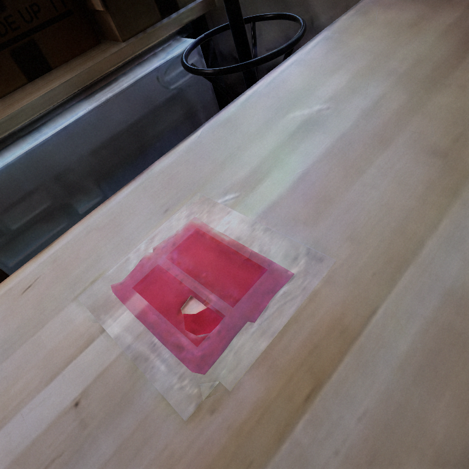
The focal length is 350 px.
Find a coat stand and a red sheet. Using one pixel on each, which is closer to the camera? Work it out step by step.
Coat stand: at (253, 63), depth ≈ 76.2 cm
Red sheet: at (142, 298), depth ≈ 37.1 cm
Comparison: 37.1 < 76.2
Answer: red sheet
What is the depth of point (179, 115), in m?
1.14
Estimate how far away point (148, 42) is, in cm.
102.9
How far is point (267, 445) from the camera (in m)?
0.26
